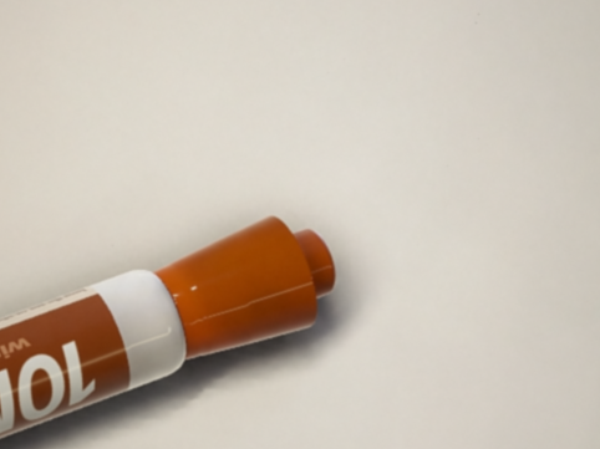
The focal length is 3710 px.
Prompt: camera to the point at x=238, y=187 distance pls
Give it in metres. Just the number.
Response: 0.607

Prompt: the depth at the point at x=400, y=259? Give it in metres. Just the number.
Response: 0.606

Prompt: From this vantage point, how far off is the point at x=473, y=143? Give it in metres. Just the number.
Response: 0.618

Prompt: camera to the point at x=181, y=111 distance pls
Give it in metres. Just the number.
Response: 0.611

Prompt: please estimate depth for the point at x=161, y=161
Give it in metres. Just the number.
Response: 0.606

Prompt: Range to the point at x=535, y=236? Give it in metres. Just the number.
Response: 0.612

